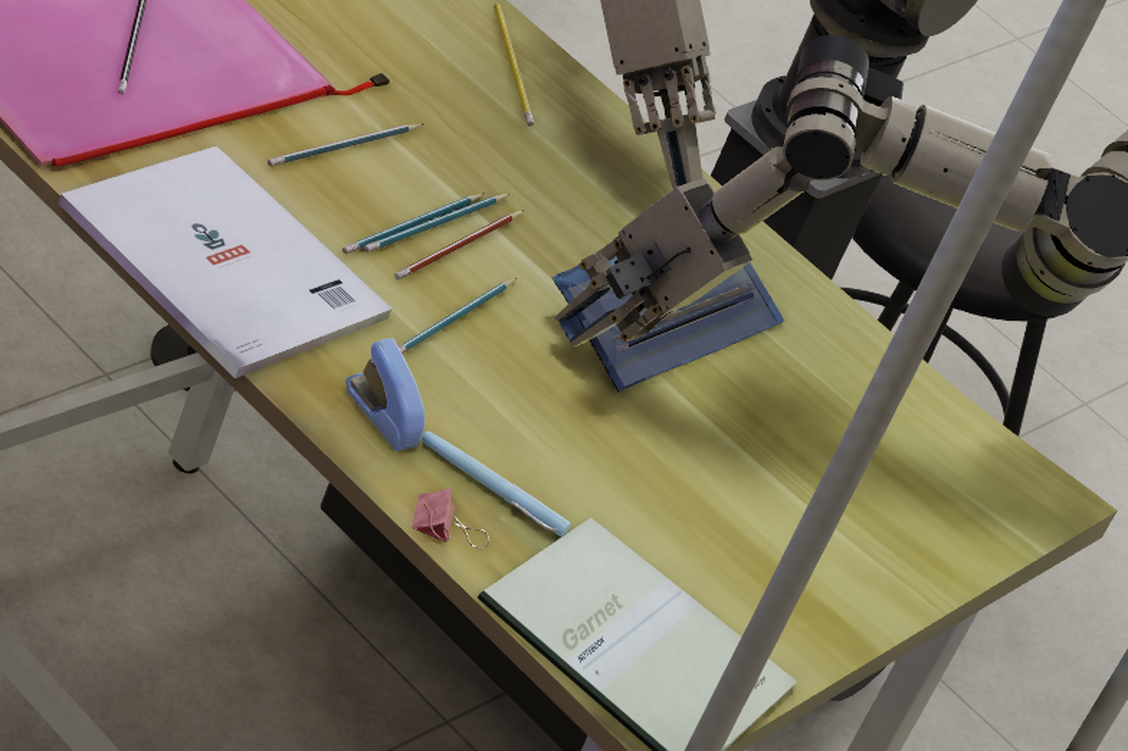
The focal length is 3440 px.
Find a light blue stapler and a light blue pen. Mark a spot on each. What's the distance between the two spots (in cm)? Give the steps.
Light blue stapler: pixel (399, 419), depth ≈ 285.1 cm
Light blue pen: pixel (512, 495), depth ≈ 284.4 cm
Offset in the image plane ≈ 11.3 cm
Depth offset = 285.1 − 284.4 = 0.7 cm
Total distance = √(offset in the image plane² + depth offset²) = √(11.3² + 0.7²) = 11.3 cm
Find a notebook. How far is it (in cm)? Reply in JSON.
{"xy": [610, 610], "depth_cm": 277.9}
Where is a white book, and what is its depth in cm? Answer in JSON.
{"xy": [164, 239], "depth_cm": 296.9}
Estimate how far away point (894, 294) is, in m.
4.206
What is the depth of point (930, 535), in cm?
297.4
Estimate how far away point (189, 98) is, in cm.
315.0
